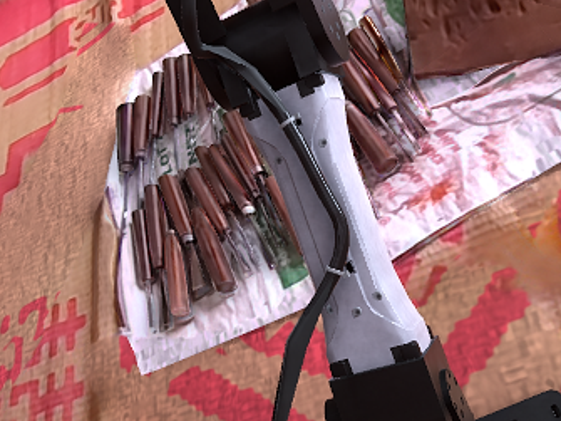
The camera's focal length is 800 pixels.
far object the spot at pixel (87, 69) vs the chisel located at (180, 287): The spot at pixel (87, 69).
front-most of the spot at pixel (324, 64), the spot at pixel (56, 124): The spot at pixel (324, 64).
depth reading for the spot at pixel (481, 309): 27 inches.
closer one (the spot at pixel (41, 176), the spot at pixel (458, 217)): The spot at pixel (458, 217).
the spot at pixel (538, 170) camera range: 29 inches.
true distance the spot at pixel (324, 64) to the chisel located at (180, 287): 15 inches.
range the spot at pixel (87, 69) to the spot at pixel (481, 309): 29 inches.
